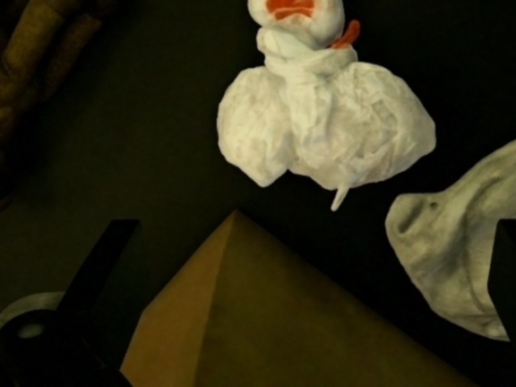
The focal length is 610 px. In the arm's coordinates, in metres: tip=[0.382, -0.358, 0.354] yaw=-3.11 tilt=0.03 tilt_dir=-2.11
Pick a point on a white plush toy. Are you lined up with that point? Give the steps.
White plush toy: at (336, 139)
Where the gripper would land: (307, 27)
Gap right in the image ~ 0.019 m
Gap up in the image ~ -0.068 m
Image right, in the arm's axes = (cos(yaw), sin(yaw)) = (cos(-3.11), sin(-3.11)) = (-1.000, -0.032)
Image up, in the arm's axes = (-sin(yaw), cos(yaw)) = (0.032, -1.000)
Move = gap right * image right + gap up * image up = 0.019 * (-1.000, -0.032) + (-0.068) * (0.032, -1.000) = (-0.021, 0.067) m
Target = tip + move = (0.382, -0.358) + (-0.021, 0.067) = (0.361, -0.291) m
Length of the move = sqrt((-0.021)**2 + 0.067**2) = 0.070 m
Lined up (within 0.02 m)? 0.070 >= 0.02, so no
